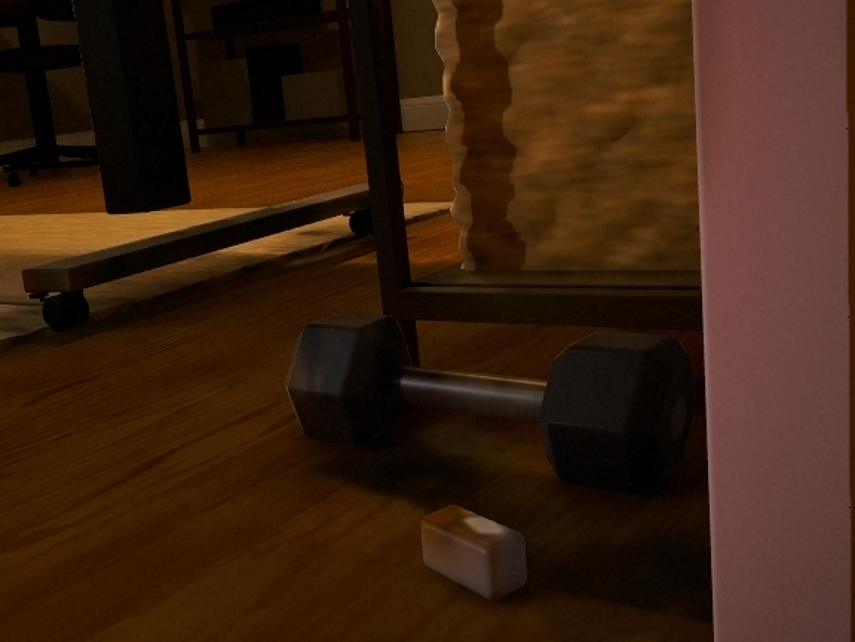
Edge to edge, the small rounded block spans 3 centimetres.
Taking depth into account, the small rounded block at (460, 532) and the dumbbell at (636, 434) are 12 centimetres apart.
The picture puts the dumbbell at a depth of 55 centimetres.
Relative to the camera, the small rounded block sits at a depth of 49 centimetres.
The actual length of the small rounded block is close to 6 centimetres.
